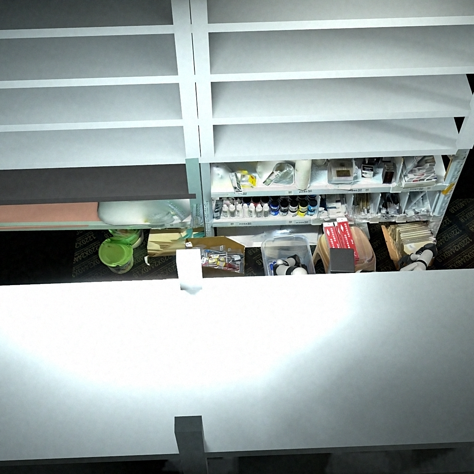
| true width of the green tub at pixel (110, 252) | 22 cm. |
| true distance the cardboard box at pixel (225, 240) to the green tub at pixel (110, 252) | 74 cm. |
| the cardboard box at pixel (225, 240) observed depth | 456 cm. |
